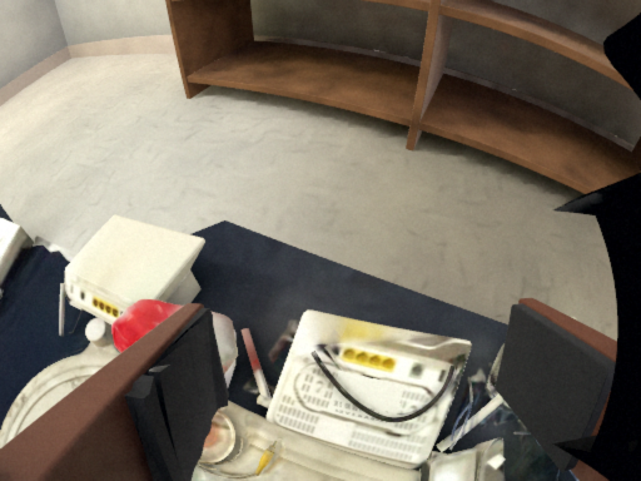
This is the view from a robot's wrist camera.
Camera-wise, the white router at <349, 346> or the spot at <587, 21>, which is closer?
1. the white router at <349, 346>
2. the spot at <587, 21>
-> 1
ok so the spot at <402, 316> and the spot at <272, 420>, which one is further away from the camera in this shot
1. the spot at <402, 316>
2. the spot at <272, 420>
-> 1
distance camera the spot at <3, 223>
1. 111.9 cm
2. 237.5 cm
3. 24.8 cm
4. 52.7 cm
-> 4
